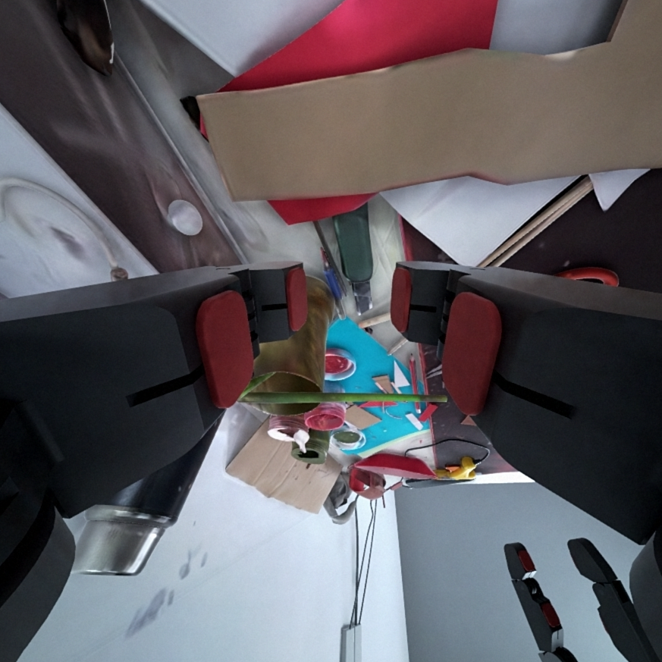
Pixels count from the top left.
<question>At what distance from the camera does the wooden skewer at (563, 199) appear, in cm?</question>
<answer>17 cm</answer>
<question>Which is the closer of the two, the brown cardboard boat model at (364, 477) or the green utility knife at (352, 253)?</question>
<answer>The green utility knife</answer>
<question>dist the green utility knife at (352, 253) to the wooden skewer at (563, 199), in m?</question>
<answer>0.15 m</answer>
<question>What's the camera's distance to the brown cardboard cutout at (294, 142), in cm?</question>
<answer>13 cm</answer>
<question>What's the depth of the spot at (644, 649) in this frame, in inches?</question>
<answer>12 in</answer>
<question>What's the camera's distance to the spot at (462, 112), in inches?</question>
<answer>5 in</answer>
